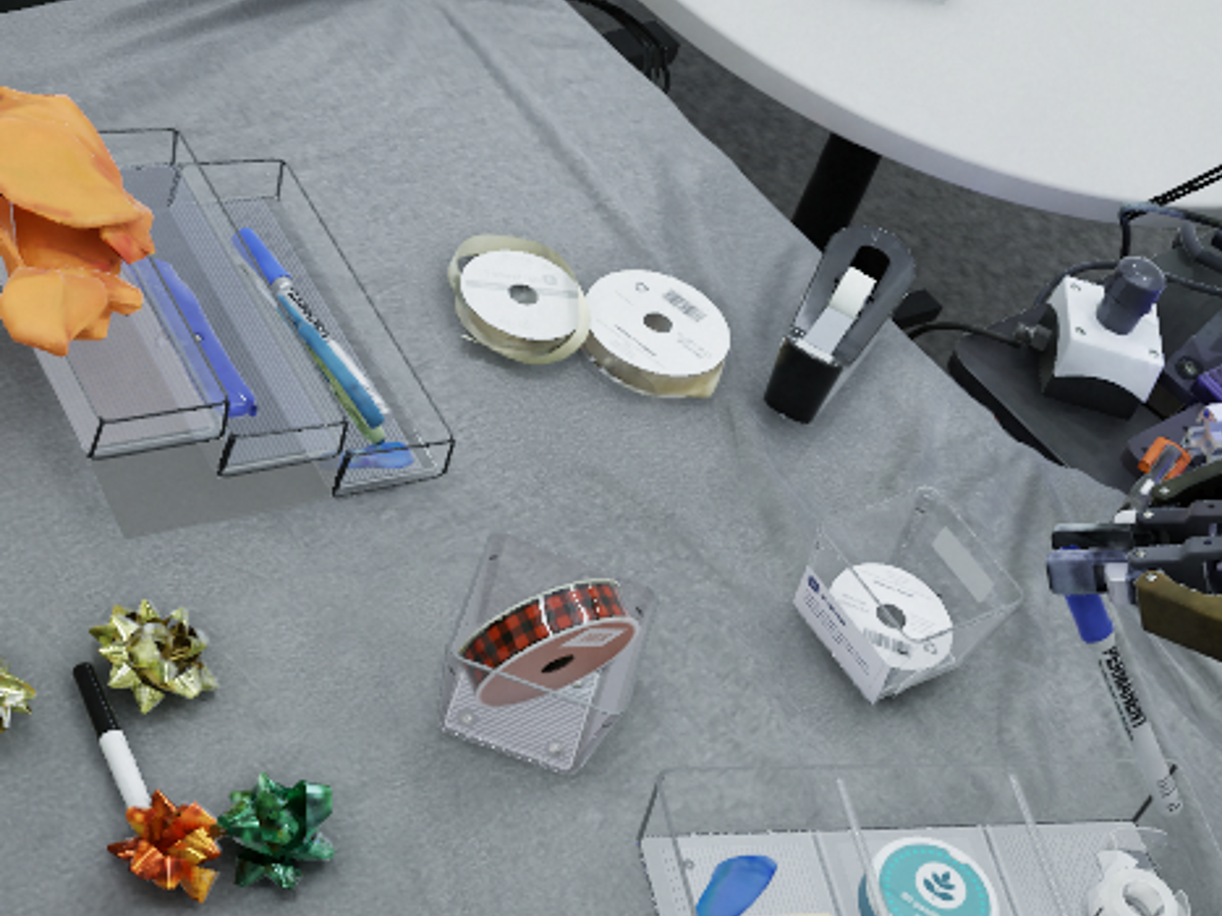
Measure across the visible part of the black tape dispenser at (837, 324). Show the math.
Physical size ≈ 5.4 cm
Endpoints: (801, 306), (873, 342)
Size in pixels = √((873 − 801)² + (342 − 306)²) = 80 px
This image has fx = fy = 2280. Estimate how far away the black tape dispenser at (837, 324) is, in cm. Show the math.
Distance from the camera = focal length × physical size ÷ size in pixels = 2280 × 5.4 ÷ 80 = 153.9 cm
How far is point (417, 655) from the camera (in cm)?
127.2
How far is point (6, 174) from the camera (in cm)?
122.1
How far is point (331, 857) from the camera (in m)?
1.146
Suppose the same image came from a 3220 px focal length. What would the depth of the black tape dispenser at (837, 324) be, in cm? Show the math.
Distance from the camera = focal length × physical size ÷ size in pixels = 3220 × 5.4 ÷ 80 = 217.3 cm
